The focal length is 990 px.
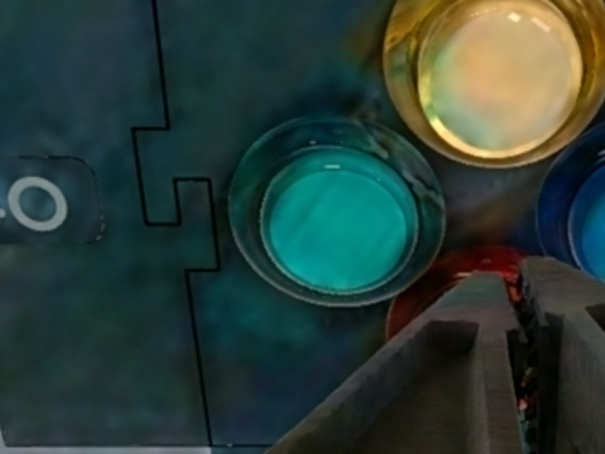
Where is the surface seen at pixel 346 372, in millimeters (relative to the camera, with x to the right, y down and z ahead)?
(8, 25, 173)

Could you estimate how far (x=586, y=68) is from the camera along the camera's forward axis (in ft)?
0.450

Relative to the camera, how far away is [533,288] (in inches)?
3.88

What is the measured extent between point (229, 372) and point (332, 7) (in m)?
0.068

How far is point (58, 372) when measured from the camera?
0.179 meters

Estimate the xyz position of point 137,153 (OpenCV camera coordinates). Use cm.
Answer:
(-2.5, -1.1, 15.7)

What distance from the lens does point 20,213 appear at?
6.47 inches

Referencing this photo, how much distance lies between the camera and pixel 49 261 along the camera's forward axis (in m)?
0.168

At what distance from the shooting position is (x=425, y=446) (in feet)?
0.248

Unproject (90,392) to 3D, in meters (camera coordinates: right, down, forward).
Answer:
(-0.037, 0.029, 0.181)

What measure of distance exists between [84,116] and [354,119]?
4.1 centimetres

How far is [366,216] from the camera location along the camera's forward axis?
14.8 centimetres

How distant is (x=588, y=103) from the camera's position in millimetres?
140

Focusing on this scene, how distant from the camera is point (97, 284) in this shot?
0.556 ft
